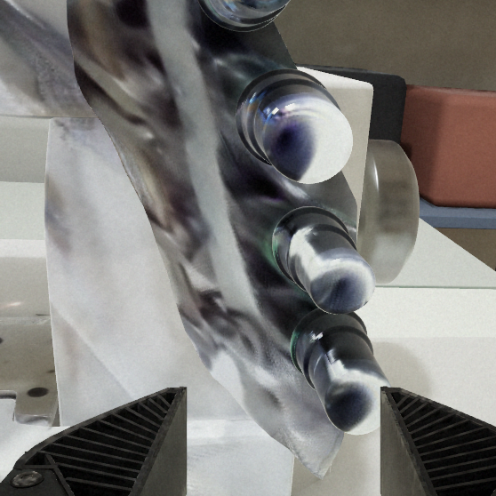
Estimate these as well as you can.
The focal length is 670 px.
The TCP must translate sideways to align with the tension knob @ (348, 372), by 0.7 inches right.
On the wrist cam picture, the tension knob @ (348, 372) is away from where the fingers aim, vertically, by 0.2 inches up.
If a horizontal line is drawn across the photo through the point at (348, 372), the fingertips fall below it.
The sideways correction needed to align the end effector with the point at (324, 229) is 0.5 inches right.
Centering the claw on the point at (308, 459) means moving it 0.3 inches right and 1.8 inches down.
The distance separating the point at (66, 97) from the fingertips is 5.3 inches.
